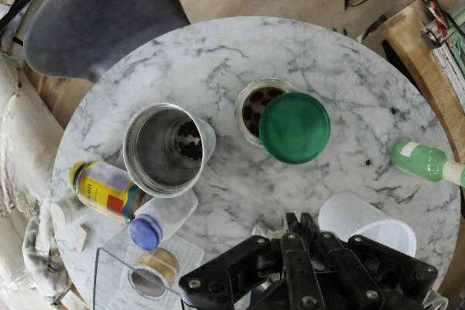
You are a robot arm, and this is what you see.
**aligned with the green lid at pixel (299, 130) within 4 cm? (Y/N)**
N

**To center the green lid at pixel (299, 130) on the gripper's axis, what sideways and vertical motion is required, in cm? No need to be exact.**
2 cm right and 7 cm up

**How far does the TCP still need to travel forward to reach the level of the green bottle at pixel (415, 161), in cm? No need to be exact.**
9 cm

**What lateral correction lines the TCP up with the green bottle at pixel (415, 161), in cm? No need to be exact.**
19 cm right

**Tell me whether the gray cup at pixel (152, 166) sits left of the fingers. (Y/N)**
Y

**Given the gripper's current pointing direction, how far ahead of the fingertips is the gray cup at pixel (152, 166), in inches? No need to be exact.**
3 in

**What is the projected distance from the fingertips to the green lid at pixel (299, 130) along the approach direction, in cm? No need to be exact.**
10 cm

